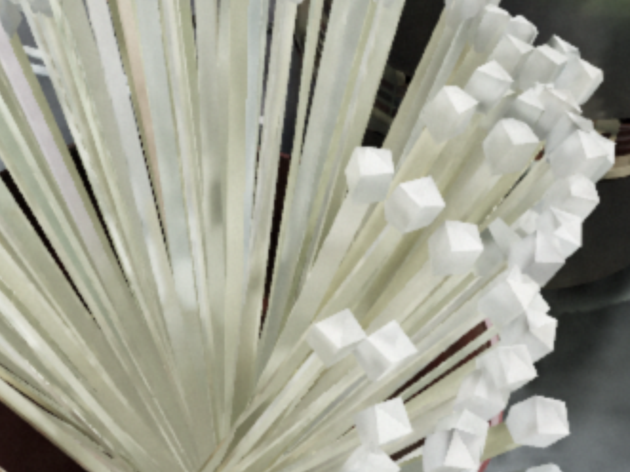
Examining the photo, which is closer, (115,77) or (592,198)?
(592,198)

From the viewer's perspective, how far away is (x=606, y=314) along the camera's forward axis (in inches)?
12.72

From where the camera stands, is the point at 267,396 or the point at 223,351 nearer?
the point at 267,396

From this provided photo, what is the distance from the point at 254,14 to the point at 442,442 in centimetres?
8.1

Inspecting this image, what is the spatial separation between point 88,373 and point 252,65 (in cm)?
5.2

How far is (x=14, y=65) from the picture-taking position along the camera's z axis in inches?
6.38

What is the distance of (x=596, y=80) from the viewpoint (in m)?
0.154

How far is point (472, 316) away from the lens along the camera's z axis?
0.134m

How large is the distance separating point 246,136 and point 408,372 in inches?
2.17

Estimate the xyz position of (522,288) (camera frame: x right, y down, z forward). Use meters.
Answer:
(0.022, 0.006, 0.126)

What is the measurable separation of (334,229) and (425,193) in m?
0.014

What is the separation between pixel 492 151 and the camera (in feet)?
0.447

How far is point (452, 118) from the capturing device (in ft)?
0.448

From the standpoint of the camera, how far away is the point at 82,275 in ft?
0.600

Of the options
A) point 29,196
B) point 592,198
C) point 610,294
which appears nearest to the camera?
point 592,198

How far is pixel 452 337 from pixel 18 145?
7.3 centimetres

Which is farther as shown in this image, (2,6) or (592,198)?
(2,6)

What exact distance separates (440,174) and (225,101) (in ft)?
0.149

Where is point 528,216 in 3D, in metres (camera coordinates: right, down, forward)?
(0.024, -0.002, 0.135)

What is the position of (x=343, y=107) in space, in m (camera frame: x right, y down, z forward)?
(0.004, -0.020, 0.182)

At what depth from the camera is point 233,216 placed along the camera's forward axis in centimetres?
18.2

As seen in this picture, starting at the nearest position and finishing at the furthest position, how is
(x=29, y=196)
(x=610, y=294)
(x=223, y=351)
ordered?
(x=29, y=196) → (x=223, y=351) → (x=610, y=294)

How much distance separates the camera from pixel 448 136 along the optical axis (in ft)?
0.454
